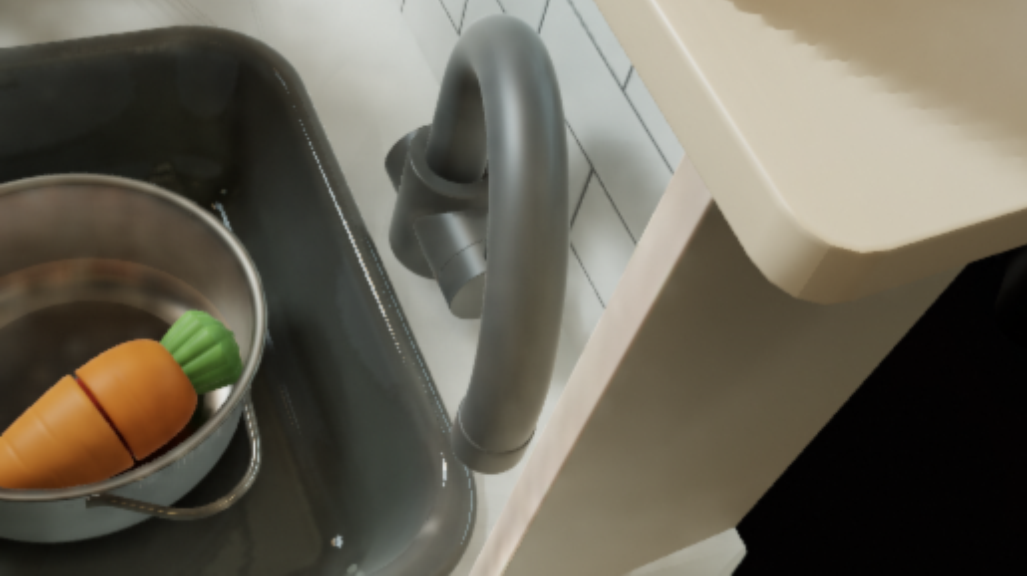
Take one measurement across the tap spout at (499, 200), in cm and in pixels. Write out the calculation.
True size ≈ 11.9 cm
Edges: (486, 14), (518, 462)
Size in the image = sqrt((518 - 486)^2 + (462 - 14)^2) = 449 px
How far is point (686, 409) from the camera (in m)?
0.27
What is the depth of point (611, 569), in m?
0.36
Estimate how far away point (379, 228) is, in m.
0.43
